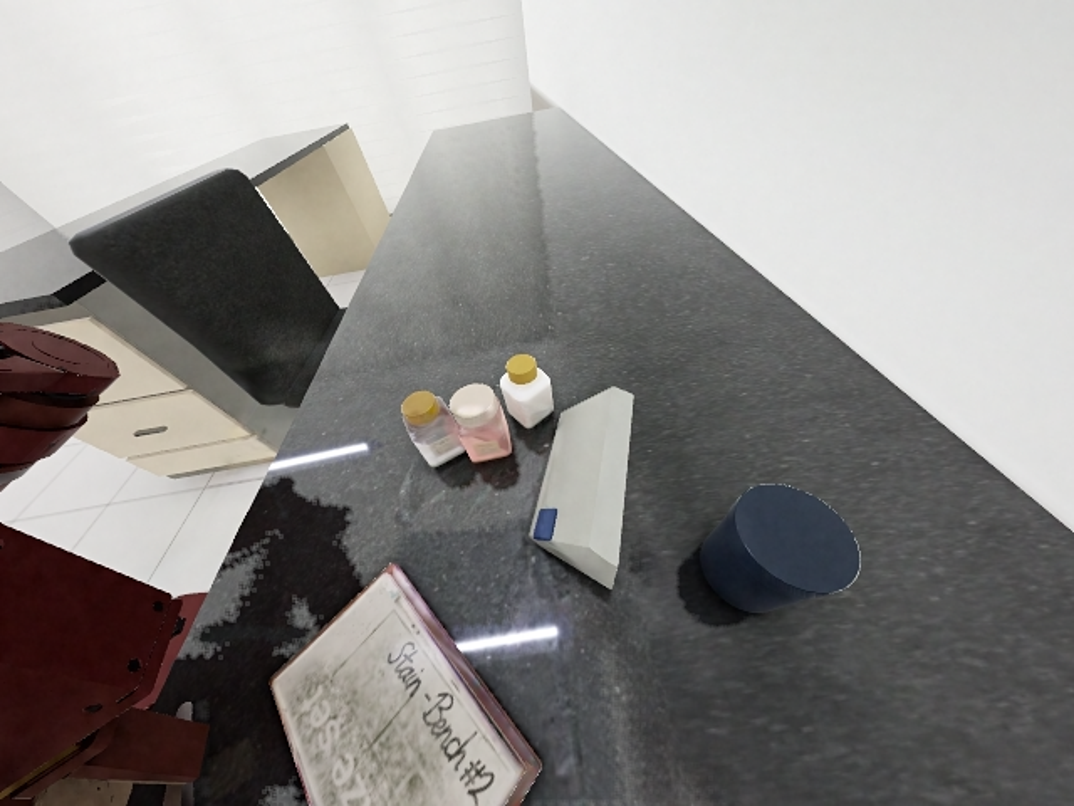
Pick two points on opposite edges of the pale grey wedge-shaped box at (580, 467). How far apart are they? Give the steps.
True span ≈ 13.1 cm
Edge pixels: (572, 565), (587, 399)
Span in pixels = √((587 - 572)² + (565 - 399)²) = 167 px
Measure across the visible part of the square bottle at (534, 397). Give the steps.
True span ≈ 4.6 cm
Edge pixels: (505, 402), (551, 395)
Span in pixels = √((551 - 505)² + (402 - 395)²) = 47 px
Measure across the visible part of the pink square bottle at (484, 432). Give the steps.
True span ≈ 4.1 cm
Edge pixels: (461, 442), (506, 424)
Span in pixels = √((506 - 461)² + (442 - 424)²) = 48 px
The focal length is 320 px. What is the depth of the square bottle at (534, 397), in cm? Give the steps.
Depth = focal length · true span / span in pixels = 320 · 4.6 / 47 = 31.3 cm
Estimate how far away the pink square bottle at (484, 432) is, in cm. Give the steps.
Depth = focal length · true span / span in pixels = 320 · 4.1 / 48 = 27.3 cm
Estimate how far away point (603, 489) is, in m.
0.200
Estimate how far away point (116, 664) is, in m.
0.121
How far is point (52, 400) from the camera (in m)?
0.247
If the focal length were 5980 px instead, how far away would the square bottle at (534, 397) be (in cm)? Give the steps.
Depth = focal length · true span / span in pixels = 5980 · 4.6 / 47 = 585.3 cm
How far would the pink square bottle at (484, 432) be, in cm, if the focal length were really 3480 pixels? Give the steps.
Depth = focal length · true span / span in pixels = 3480 · 4.1 / 48 = 297.2 cm
